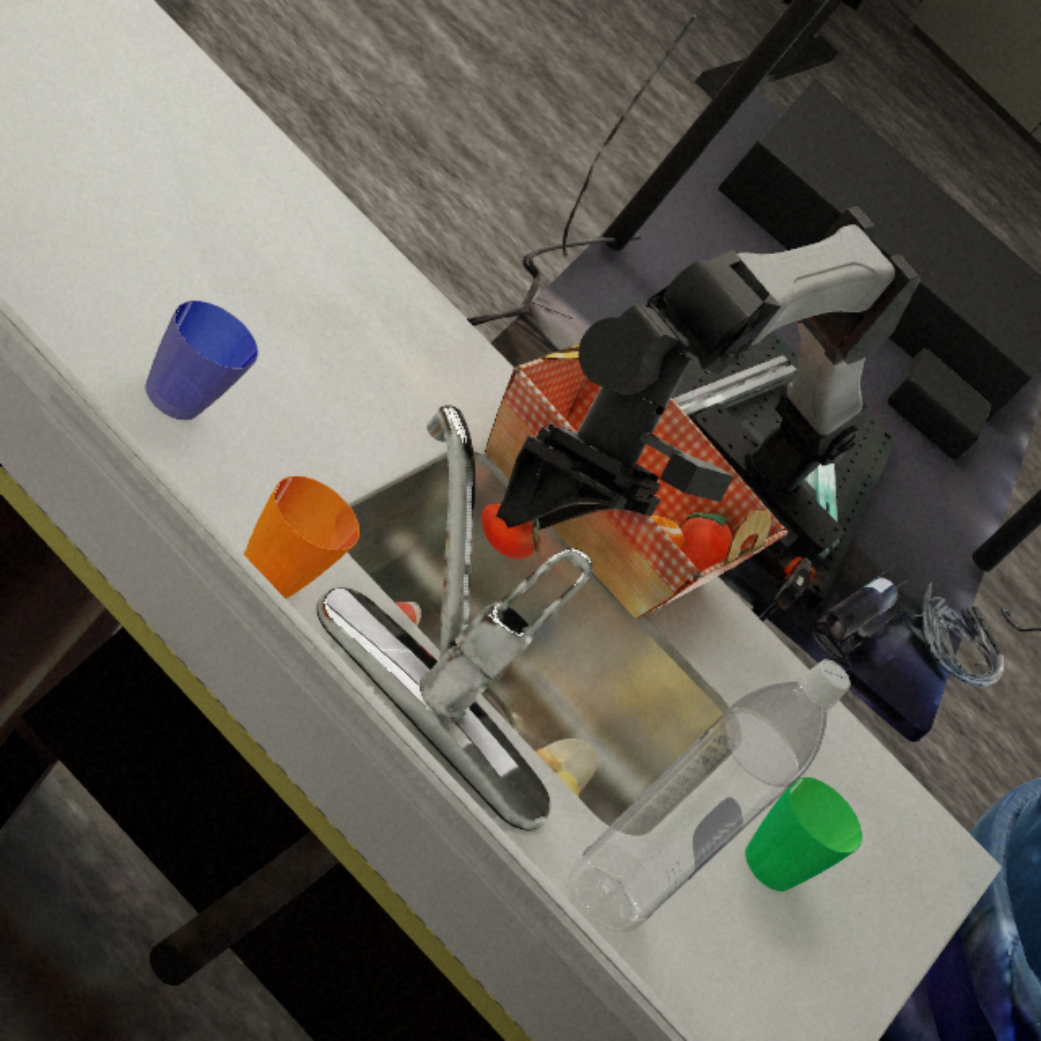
How far is the blue cup at pixel (x=213, y=353) from me, looking through this camera? Roughly is fine. Write numbers in words.
Answer:
one hundred eighty-six centimetres
Quick check: width of the blue cup at pixel (x=213, y=353)? Roughly is fine. Write numbers in words.
Answer:
seven centimetres
Before I do anything, I need to know how wide the clear water bottle at pixel (x=607, y=880) is. Roughly is fine. Write numbers in words.
Answer:
seven centimetres
How long is the blue cup at pixel (x=213, y=353), measured along its longest visible side? Roughly is fine. Write numbers in words.
Answer:
ten centimetres
